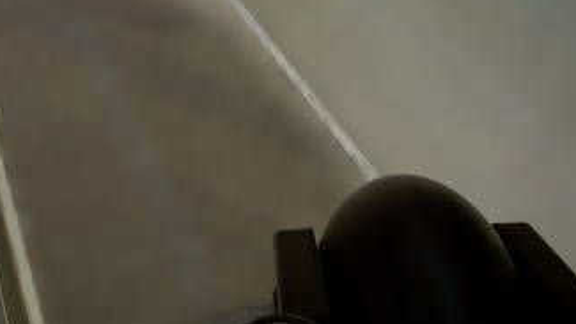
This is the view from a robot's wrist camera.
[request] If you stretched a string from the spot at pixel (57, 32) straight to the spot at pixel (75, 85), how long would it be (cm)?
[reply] It comes to 3.9 cm.
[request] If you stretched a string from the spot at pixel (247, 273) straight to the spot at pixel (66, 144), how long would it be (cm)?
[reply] It comes to 8.1 cm.
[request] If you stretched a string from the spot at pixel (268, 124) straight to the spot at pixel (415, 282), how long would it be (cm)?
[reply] It comes to 16.0 cm.
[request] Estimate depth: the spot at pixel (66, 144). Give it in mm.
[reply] The depth is 284 mm.
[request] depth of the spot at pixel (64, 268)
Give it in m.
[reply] About 0.239 m from the camera.
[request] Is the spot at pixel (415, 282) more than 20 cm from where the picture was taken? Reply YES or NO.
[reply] NO
